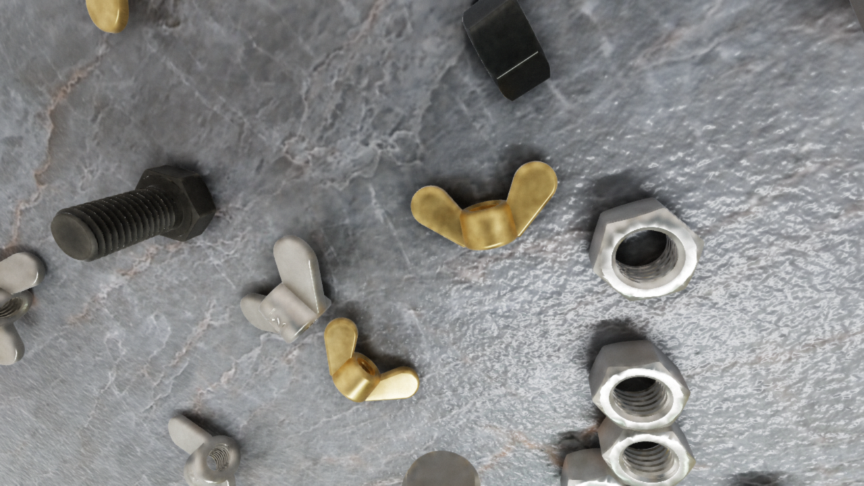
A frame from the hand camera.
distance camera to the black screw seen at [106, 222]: 113 millimetres
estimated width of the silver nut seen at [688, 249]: 28 millimetres
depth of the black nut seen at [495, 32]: 86 millimetres
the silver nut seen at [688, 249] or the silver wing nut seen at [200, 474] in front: the silver nut
